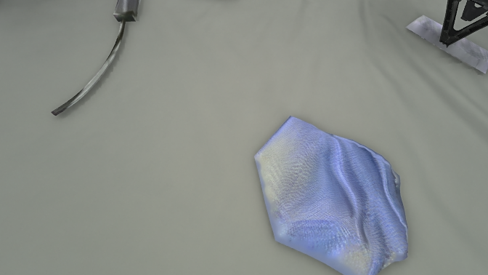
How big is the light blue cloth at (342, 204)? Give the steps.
True size ≈ 15.5 cm
Edges: (254, 159), (407, 238)
Size in the image = √((407 - 254)² + (238 - 159)²) = 172 px
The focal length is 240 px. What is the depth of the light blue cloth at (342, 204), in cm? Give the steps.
Depth = focal length · true size / size in the image = 240 · 15.5 / 172 = 21.6 cm
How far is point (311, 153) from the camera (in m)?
0.248
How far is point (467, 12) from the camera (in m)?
0.342
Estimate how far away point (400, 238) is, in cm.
21.3
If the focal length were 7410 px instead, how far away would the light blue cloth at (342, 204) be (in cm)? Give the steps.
Depth = focal length · true size / size in the image = 7410 · 15.5 / 172 = 667.8 cm
